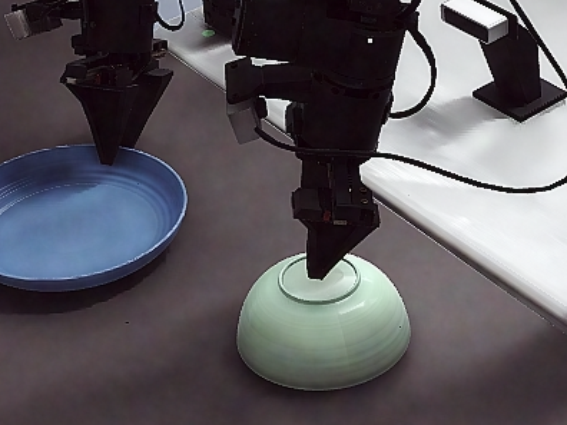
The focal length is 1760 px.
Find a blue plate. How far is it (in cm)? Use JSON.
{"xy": [45, 203], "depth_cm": 151.1}
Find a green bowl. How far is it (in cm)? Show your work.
Location: (370, 336)
Endpoints: (239, 321), (409, 321)
Apparent size = 409 − 239 = 170 px
Actual size ≈ 13.0 cm
Depth = focal length × actual size / apparent size = 1760 × 13.0 / 170 = 134.6 cm
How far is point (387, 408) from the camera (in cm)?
129.8
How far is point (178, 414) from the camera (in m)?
1.30
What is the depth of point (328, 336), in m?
1.30
